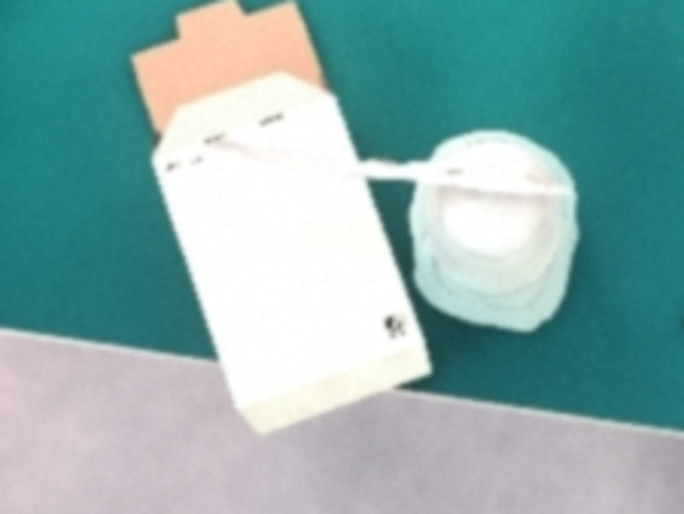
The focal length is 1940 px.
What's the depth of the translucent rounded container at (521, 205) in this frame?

around 1.57 m

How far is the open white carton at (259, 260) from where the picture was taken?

around 1.64 m

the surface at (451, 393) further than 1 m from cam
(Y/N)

Y

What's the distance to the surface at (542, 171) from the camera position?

around 1.59 m

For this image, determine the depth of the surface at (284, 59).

around 1.83 m

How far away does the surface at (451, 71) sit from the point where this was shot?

around 1.82 m

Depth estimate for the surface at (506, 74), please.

around 1.81 m

